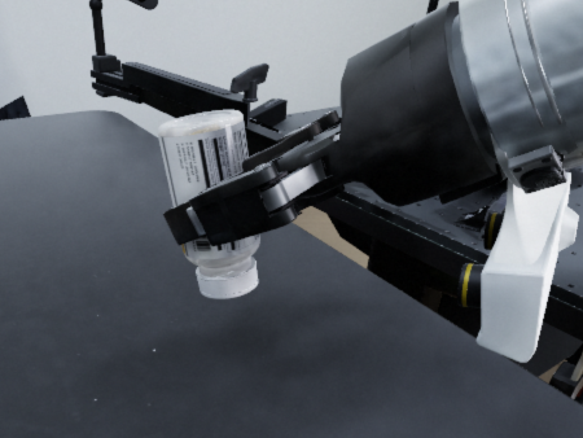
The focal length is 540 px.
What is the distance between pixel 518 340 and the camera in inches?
8.88

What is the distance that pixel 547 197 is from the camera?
0.911ft

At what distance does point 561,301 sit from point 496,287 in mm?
285

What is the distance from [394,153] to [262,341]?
18.4cm

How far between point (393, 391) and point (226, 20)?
205.8 centimetres

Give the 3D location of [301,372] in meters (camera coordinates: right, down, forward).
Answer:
(0.005, 0.102, 0.348)

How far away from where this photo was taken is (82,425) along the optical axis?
28.5 cm

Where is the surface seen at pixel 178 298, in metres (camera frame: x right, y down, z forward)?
(-0.092, 0.065, 0.420)

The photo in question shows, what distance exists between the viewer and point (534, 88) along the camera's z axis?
0.211 m

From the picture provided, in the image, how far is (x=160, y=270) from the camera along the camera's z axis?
0.460 metres

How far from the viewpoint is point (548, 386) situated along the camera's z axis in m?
0.356

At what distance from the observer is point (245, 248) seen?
331 mm

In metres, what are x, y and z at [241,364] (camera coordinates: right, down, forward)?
(-0.034, 0.098, 0.350)

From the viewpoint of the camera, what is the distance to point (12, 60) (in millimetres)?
1676

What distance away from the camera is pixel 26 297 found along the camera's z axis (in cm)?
40.5
